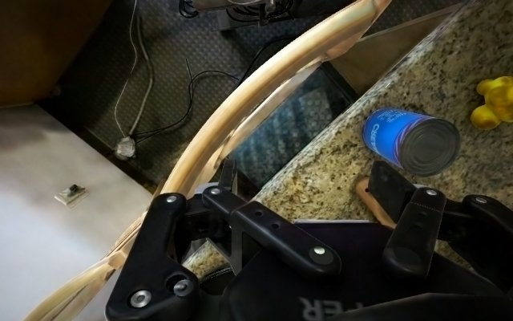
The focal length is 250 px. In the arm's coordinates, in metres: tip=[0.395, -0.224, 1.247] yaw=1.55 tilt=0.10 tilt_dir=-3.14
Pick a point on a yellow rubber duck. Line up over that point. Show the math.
Yellow rubber duck: pixel (501, 88)
Spot straight below the gripper: (259, 88)
Offset right in the picture ≈ 0.313 m
Offset up in the picture ≈ 0.047 m
Picture right, in the arm's axes = (cos(yaw), sin(yaw)) = (cos(1.55), sin(1.55)) = (0.021, 1.000)
Picture up, in the arm's axes = (-sin(yaw), cos(yaw)) = (-1.000, 0.021)
Move = offset right * picture right + offset up * picture up = 0.313 * (0.021, 1.000) + 0.047 * (-1.000, 0.021) = (-0.040, 0.314) m
New position = tip + move = (0.395, -0.224) + (-0.040, 0.314) = (0.355, 0.090) m
Length of the move = sqrt((-0.040)^2 + 0.314^2) = 0.317 m
Lined up already (within 0.02 m)? 0.317 >= 0.02, so no
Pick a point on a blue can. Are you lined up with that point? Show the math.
Blue can: pixel (418, 152)
Spot straight below the gripper: (259, 88)
Offset right in the picture ≈ 0.173 m
Offset up in the picture ≈ -0.028 m
Picture right, in the arm's axes = (cos(yaw), sin(yaw)) = (cos(1.55), sin(1.55)) = (0.021, 1.000)
Picture up, in the arm's axes = (-sin(yaw), cos(yaw)) = (-1.000, 0.021)
Move = offset right * picture right + offset up * picture up = 0.173 * (0.021, 1.000) + (-0.028) * (-1.000, 0.021) = (0.032, 0.172) m
New position = tip + move = (0.395, -0.224) + (0.032, 0.172) = (0.427, -0.052) m
Length of the move = sqrt(0.032^2 + 0.172^2) = 0.175 m
Lined up (within 0.02 m)? 0.175 >= 0.02, so no
